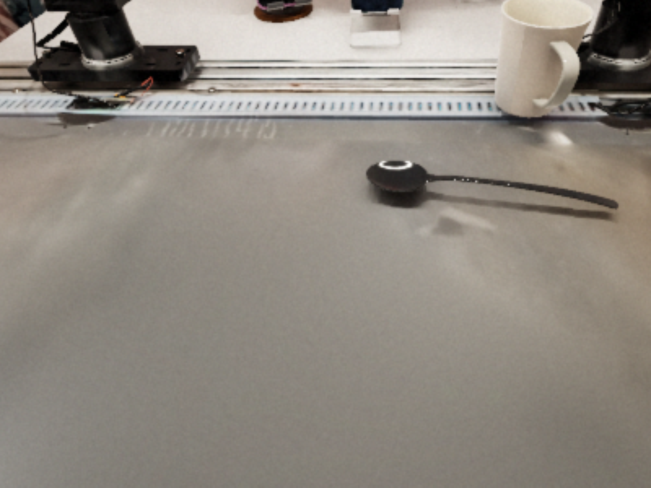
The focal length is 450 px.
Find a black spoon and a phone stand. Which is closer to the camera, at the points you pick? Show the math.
Black spoon: at (399, 171), depth ≈ 40.5 cm
Phone stand: at (380, 33), depth ≈ 63.1 cm
Depths: 40.5 < 63.1
Closer to the camera: black spoon
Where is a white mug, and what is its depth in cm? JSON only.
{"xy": [534, 67], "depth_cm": 42.0}
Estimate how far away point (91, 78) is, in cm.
55.1
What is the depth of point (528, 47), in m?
0.410
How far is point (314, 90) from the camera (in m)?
0.546
